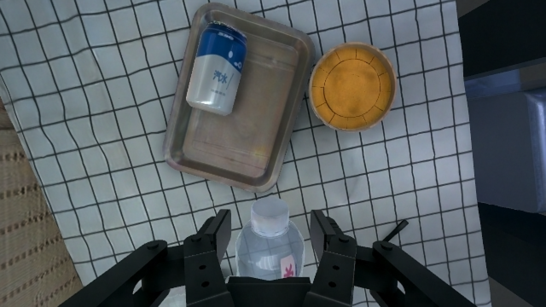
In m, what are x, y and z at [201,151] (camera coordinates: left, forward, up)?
(0.114, 0.336, 0.003)

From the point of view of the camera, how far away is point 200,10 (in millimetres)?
299

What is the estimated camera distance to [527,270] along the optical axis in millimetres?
440

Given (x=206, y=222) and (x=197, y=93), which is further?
(x=197, y=93)

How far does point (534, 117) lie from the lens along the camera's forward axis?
394mm

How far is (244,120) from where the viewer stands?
0.331 metres

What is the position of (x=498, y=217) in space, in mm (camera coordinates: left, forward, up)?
(-574, 534, -162)

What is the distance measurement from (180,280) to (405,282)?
3.78 inches

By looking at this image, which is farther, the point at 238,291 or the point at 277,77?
the point at 277,77

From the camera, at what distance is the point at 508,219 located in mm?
517

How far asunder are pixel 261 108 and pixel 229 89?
0.066 metres

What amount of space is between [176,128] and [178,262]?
10.33 inches

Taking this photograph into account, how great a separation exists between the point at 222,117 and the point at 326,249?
266 millimetres

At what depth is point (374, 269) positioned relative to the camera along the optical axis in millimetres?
96

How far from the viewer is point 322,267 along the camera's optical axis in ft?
0.251

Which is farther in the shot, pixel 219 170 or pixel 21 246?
pixel 21 246

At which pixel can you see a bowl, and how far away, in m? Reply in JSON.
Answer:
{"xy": [386, 63], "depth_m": 0.277}

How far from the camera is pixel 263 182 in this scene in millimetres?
335
